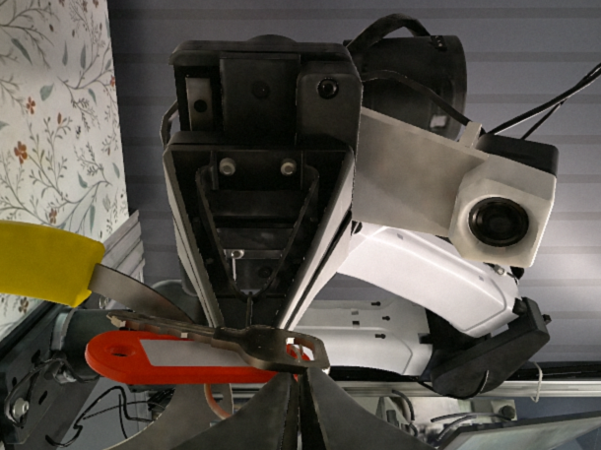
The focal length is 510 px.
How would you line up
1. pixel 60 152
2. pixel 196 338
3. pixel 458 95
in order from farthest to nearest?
pixel 60 152 > pixel 458 95 > pixel 196 338

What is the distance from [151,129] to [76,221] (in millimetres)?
230

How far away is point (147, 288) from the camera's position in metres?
0.121

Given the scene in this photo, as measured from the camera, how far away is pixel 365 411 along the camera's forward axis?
73 millimetres

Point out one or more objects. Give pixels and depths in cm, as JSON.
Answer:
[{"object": "red key tag", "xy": [163, 353], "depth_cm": 10.7}]

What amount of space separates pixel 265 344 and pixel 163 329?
0.023m

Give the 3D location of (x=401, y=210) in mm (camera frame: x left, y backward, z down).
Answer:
(-42, -212, -6)

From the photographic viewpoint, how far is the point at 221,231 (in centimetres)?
18.2

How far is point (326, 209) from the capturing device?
0.527 ft

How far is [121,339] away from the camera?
108 millimetres

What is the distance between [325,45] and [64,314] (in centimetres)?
38.8

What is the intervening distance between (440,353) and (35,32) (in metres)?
0.458

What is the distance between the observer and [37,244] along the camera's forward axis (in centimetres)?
11.5

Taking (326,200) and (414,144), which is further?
(414,144)

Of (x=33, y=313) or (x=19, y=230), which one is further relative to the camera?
(x=33, y=313)

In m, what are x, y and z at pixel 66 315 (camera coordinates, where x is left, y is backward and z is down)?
(0.212, -0.465, 0.082)

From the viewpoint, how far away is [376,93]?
0.833ft

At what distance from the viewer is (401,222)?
0.705 ft
